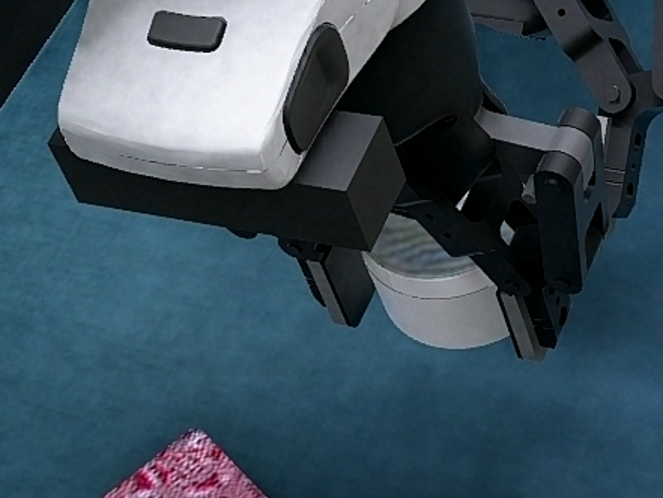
The distance between the camera and the spot at pixel (329,480) comes out to 91.6 cm.
The 3D distance between the spot at pixel (552,419) and the round jar located at (447,316) comes to 12.5 cm.
From the lens, the round jar located at (447,316) is about 79.6 cm away.
From where the picture was taken, the spot at pixel (247,331) is about 97.0 cm away.
The direct distance between the spot at pixel (247,331) and the spot at pixel (181,455) works out to 7.1 cm.
The z-distance from the camera to the spot at pixel (104,194) is 68.1 cm.
Along the camera's viewing axis, the spot at pixel (181,455) is 91.9 cm out.
